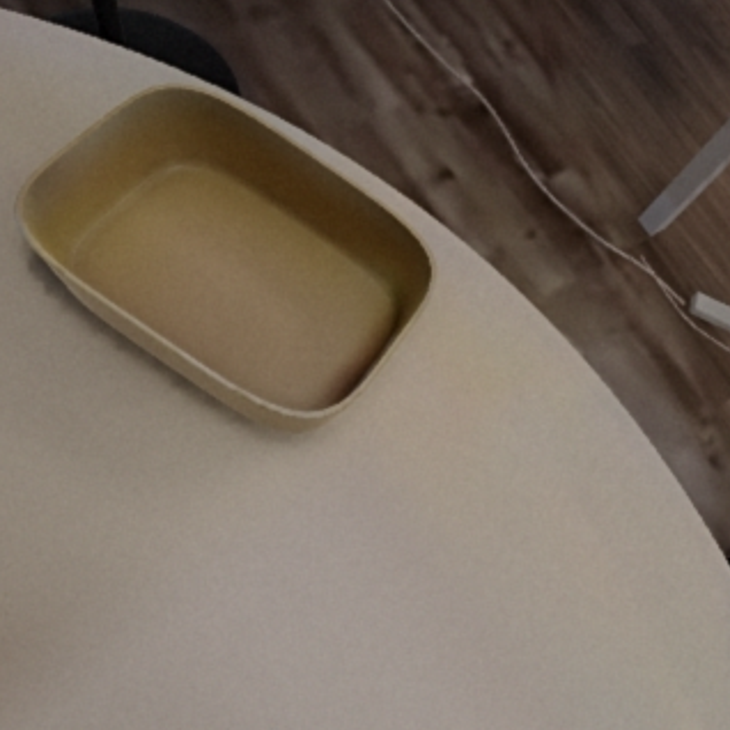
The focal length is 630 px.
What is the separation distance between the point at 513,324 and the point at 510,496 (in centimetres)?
9.8

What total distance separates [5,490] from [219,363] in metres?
0.102

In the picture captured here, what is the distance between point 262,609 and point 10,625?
0.096m

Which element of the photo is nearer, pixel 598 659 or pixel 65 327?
pixel 598 659

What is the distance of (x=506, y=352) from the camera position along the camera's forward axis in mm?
342

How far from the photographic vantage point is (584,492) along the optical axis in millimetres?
317

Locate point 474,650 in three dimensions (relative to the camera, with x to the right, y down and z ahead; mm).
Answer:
(51, 130, 277)

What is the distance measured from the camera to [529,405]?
1.088 feet

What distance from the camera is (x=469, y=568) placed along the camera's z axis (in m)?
0.292

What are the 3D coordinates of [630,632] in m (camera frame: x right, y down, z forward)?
(0.130, 0.131, 0.291)

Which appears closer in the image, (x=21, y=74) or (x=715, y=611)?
(x=715, y=611)

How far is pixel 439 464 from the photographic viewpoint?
310 millimetres

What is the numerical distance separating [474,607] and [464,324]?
5.78 inches

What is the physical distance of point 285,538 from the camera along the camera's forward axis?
0.934 feet

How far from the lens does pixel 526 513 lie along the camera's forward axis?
0.307m

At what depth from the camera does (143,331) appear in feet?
0.863
